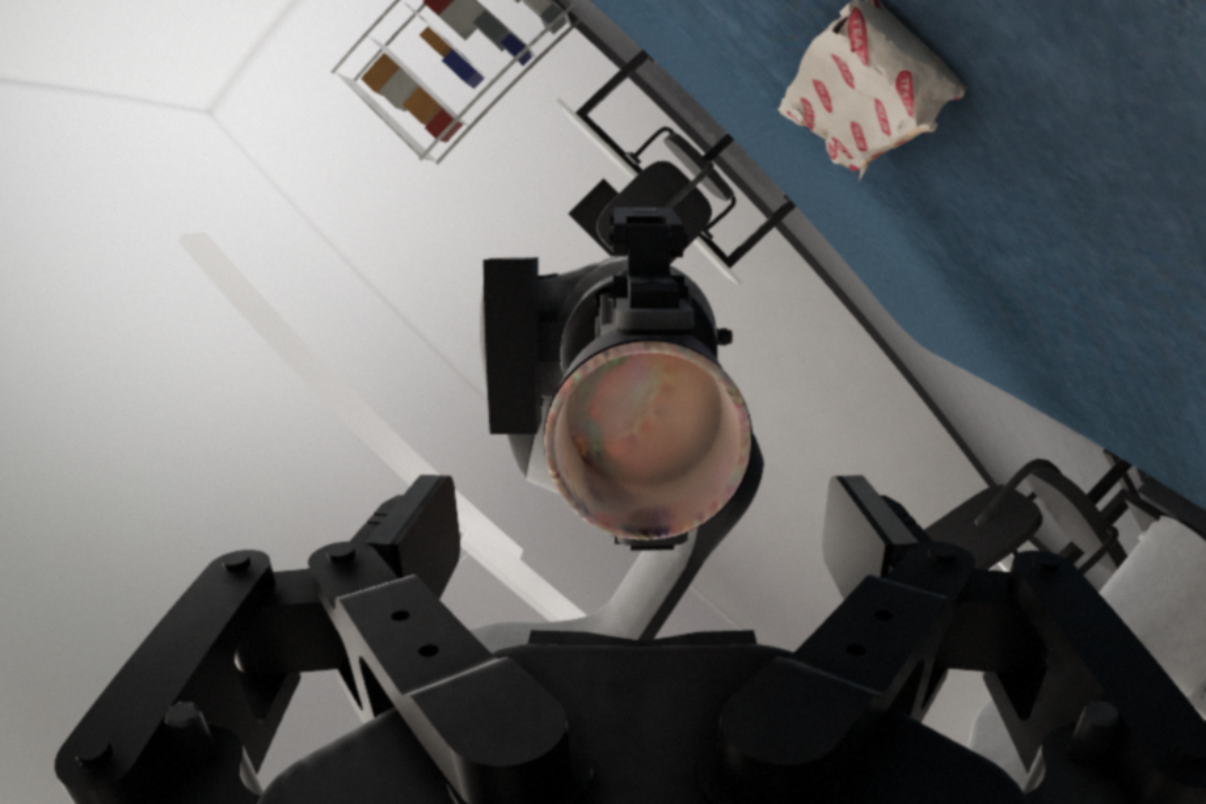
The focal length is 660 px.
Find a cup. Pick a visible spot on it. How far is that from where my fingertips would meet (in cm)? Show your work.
Where the fingertips would meet: pixel (641, 506), depth: about 15.2 cm
Cup: pixel (612, 454), depth: about 21.7 cm
Forward = object depth - fingertip depth = 21.7 - 15.2 = 6.5 cm
Right of the fingertips: about -1.1 cm
Down from the fingertips: about -0.7 cm
Distance = sqrt(forward^2 + right^2 + down^2) = sqrt(6.5^2 + (-1.1)^2 + (-0.7)^2) = 6.6 cm
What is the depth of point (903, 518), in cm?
12.8
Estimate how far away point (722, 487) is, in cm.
18.6
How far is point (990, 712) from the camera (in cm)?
42.3
